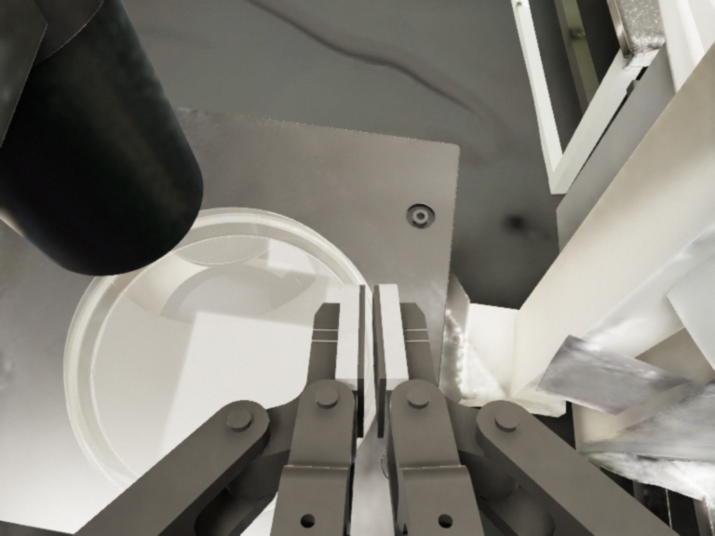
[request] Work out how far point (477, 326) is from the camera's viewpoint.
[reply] Close to 23.0 centimeters.
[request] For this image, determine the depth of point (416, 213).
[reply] Point (416, 213) sits about 23.7 centimeters away.
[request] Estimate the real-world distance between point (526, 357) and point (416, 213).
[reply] Somewhere around 7.5 centimeters.
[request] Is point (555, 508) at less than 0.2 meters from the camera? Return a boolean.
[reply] true
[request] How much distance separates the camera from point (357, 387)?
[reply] 13.0 centimeters.
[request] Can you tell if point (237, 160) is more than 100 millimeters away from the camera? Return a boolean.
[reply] true
